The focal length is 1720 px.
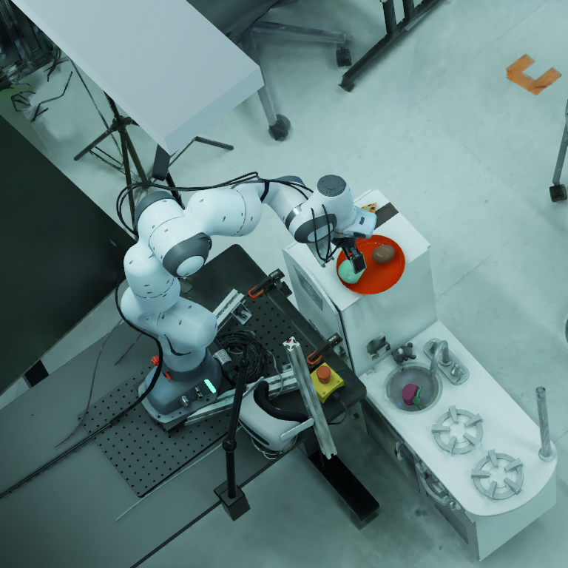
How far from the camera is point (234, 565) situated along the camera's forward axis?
5.03 metres

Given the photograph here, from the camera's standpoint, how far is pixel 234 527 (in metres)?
5.09

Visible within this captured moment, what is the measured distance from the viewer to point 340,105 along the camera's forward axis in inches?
228.97

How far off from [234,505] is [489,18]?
91.36 inches

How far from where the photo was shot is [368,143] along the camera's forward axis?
5.72m

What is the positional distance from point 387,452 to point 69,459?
39.73 inches

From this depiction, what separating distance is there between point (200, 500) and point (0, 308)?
845 millimetres

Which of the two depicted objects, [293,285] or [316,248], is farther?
[293,285]

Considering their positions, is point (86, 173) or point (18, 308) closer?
point (18, 308)

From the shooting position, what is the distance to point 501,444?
4612mm

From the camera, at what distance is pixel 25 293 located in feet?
15.66

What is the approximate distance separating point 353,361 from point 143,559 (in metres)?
0.82

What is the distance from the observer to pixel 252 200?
3.98 meters

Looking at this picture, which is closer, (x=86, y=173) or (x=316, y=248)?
(x=316, y=248)

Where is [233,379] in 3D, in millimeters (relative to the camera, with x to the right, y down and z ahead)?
(-131, 248, 4453)

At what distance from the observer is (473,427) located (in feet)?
15.25

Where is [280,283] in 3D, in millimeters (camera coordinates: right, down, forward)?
(-9, -1, 4669)
